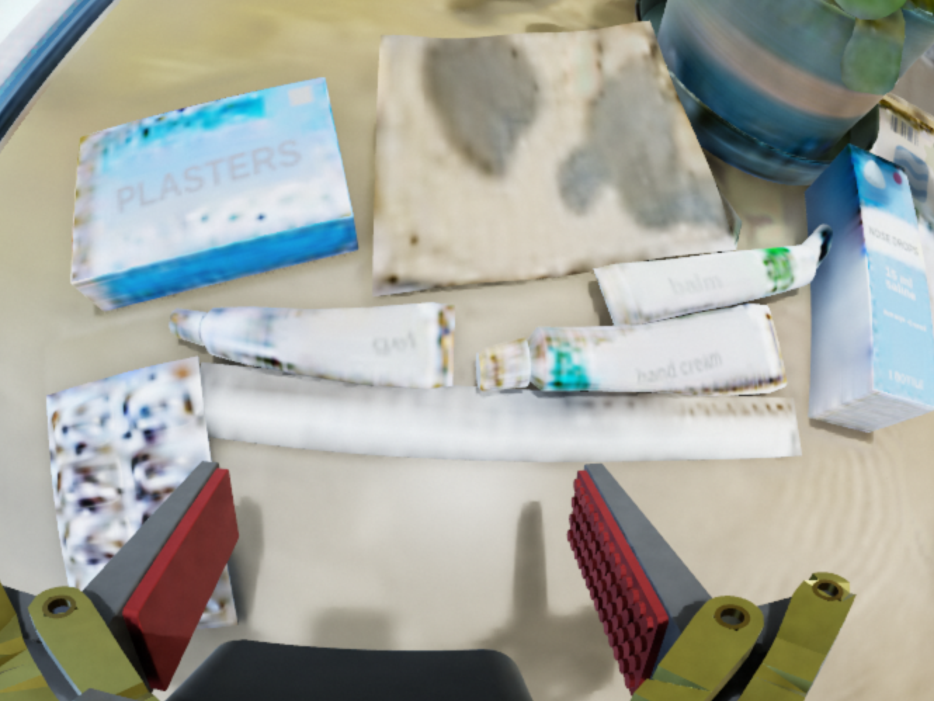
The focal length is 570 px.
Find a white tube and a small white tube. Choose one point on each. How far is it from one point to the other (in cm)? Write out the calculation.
White tube: pixel (760, 271), depth ≈ 20.0 cm
Small white tube: pixel (409, 351), depth ≈ 19.7 cm
Difference across the image ≈ 14.4 cm
Depth difference = 20.0 - 19.7 = 0.3 cm
Total distance = √(difference across the image² + depth difference²) = √(14.4² + 0.3²) = 14.4 cm
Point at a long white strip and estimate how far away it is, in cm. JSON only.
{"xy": [377, 431], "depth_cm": 18.6}
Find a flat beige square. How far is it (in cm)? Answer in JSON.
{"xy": [573, 188], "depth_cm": 21.8}
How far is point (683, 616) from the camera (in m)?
0.074
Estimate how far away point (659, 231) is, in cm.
21.7
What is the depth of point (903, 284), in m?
0.168
